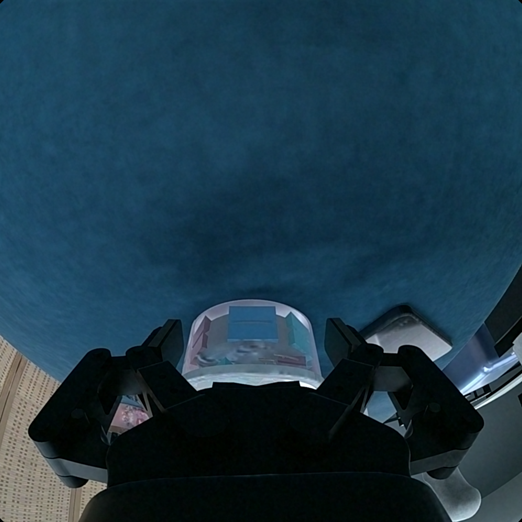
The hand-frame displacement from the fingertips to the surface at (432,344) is 19.8 cm right, 6.4 cm down and 6.1 cm forward.
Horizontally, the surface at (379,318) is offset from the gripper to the right.
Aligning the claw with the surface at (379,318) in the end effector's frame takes 10.6 cm right and 1.4 cm down.
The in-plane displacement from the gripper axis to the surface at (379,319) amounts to 10.6 cm right and 1.5 cm down.
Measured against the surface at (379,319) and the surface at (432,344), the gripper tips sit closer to the surface at (379,319).
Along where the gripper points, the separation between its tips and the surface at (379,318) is 4.0 cm.
